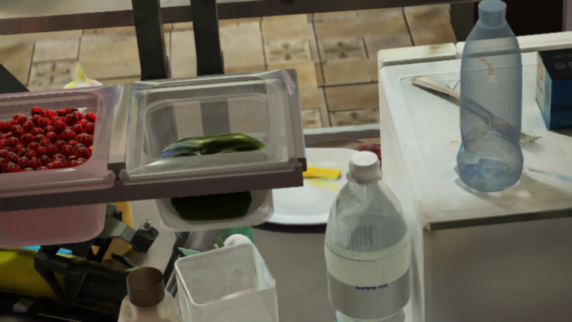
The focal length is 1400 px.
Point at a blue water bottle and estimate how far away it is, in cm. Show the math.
Pixel: (497, 115)
Endpoints: (459, 106), (522, 106)
Size in pixels = 522 - 459 = 63 px
Physical size ≈ 6.3 cm
Distance from the camera = focal length · physical size / size in pixels = 1400 · 6.3 / 63 = 140.0 cm
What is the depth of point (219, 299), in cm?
171.8
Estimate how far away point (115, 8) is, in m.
2.760
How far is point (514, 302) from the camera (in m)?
1.492
